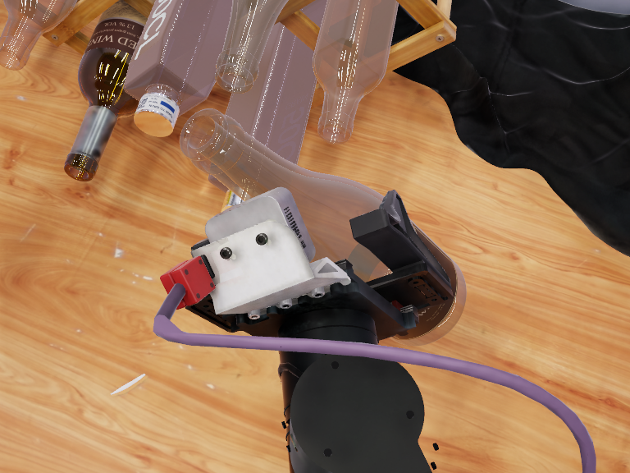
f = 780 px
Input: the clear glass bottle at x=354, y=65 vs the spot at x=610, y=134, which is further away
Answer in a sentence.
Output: The farther one is the spot at x=610, y=134.
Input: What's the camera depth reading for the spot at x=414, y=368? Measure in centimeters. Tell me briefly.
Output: 70.3 centimeters, roughly.
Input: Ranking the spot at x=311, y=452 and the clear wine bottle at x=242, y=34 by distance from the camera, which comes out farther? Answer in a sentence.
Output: The clear wine bottle at x=242, y=34 is farther.
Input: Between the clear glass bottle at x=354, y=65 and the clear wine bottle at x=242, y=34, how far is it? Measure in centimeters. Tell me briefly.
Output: Approximately 12.5 centimeters.
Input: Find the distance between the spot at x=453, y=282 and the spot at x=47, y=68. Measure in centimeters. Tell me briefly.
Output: 54.5 centimeters or so.
